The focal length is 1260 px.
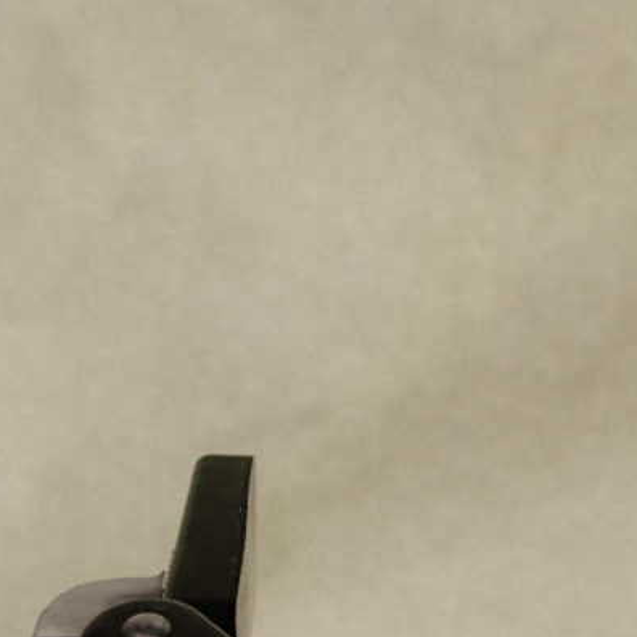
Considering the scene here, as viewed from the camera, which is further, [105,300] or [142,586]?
[105,300]

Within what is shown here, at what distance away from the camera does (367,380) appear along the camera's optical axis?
27.2 cm

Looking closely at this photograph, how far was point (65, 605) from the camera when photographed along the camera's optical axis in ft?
0.409

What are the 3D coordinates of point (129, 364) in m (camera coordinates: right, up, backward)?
(-0.041, -0.010, -0.273)

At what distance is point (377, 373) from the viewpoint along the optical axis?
0.271m

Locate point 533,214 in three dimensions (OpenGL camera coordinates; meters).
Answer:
(0.044, 0.021, -0.257)

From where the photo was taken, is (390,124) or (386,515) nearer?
(390,124)

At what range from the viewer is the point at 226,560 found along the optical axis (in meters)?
0.127

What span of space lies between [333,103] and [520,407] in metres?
0.077

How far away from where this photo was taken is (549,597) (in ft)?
0.944

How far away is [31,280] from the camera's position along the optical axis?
26.8cm

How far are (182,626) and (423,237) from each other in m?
0.159

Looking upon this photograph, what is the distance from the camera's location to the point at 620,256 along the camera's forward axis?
0.259 meters

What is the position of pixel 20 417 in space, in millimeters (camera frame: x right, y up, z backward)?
(-65, -22, -279)

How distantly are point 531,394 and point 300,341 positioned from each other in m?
0.051

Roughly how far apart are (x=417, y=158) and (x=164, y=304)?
0.203 ft

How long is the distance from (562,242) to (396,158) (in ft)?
0.127

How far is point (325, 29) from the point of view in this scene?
0.808 ft

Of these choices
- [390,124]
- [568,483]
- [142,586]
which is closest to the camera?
[142,586]

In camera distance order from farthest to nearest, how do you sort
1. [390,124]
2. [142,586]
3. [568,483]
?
1. [568,483]
2. [390,124]
3. [142,586]

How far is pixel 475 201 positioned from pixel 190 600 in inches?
5.99

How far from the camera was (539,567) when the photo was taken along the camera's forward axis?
28.5 centimetres
